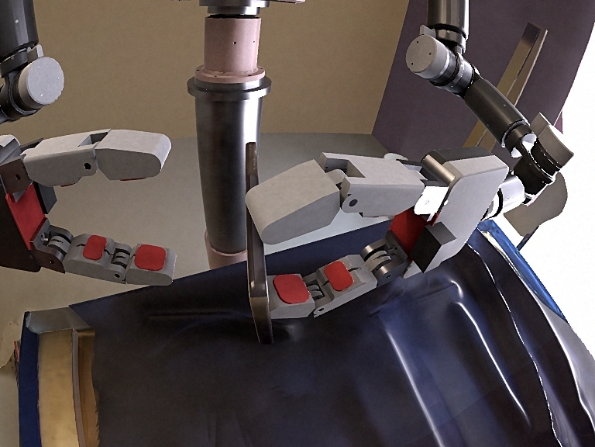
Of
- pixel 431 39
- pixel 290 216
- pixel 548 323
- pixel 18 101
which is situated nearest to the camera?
pixel 290 216

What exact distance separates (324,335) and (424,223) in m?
0.229

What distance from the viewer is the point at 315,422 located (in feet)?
0.943

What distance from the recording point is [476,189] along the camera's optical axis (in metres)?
0.223

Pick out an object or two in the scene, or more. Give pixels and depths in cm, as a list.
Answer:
- gold-beige smartphone [262,320]: 15.8 cm

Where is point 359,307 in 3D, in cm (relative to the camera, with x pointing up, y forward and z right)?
(-13.1, 41.2, 9.6)

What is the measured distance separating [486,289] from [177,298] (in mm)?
547

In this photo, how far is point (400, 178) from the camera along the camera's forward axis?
0.181m

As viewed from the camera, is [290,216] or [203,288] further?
[203,288]

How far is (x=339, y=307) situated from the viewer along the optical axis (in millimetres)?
410

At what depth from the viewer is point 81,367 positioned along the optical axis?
27.5 centimetres

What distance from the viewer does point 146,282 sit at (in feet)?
0.803

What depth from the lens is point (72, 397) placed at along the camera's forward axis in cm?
22.8

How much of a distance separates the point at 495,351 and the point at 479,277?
0.150 metres

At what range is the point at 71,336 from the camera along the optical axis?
0.287 meters

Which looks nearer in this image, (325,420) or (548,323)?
(325,420)

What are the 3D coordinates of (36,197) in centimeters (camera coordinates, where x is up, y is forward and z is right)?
(2.6, 18.9, -26.2)

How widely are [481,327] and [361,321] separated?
24.4 cm
